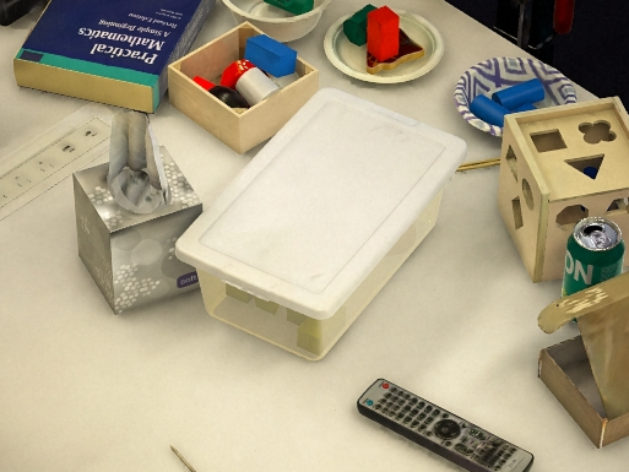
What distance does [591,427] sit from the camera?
2734 millimetres

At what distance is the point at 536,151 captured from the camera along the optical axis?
289.4 centimetres

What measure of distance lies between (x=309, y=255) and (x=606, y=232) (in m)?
0.333

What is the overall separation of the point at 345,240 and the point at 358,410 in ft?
0.618

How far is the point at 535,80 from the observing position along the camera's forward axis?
3.138 meters

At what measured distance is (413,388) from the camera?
280.3 centimetres

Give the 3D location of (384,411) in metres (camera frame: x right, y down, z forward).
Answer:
(0.076, 0.190, 2.746)

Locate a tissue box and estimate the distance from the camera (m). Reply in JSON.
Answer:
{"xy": [151, 194], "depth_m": 2.851}

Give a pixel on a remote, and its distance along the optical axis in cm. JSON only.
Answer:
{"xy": [404, 419], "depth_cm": 273.6}

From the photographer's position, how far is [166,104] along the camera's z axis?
3.147 meters

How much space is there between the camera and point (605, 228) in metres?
2.819

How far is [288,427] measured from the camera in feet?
9.048

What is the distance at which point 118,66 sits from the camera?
10.261 feet

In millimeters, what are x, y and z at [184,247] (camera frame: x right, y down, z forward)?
(-143, 12, 2784)

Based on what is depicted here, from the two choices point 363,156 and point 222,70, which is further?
point 222,70

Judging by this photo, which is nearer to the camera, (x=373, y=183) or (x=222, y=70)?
(x=373, y=183)

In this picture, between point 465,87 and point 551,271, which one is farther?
point 465,87

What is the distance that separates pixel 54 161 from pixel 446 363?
569mm

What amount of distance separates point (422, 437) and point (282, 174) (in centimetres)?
35.9
